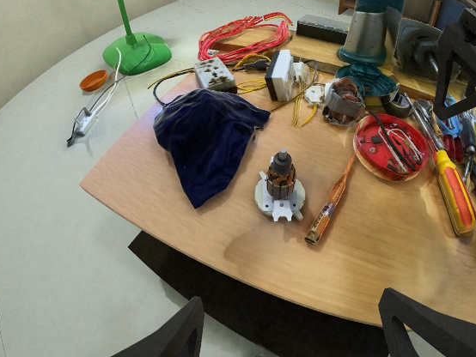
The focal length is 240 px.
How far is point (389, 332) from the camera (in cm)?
7.8
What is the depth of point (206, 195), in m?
0.255
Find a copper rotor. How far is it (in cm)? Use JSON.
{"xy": [277, 185], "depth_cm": 22.5}
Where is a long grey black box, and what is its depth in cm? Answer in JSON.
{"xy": [315, 23], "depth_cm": 49.6}
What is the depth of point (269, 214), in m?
0.244
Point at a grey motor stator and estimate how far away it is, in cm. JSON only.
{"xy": [338, 108], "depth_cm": 33.1}
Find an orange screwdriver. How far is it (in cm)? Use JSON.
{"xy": [332, 198], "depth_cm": 24.9}
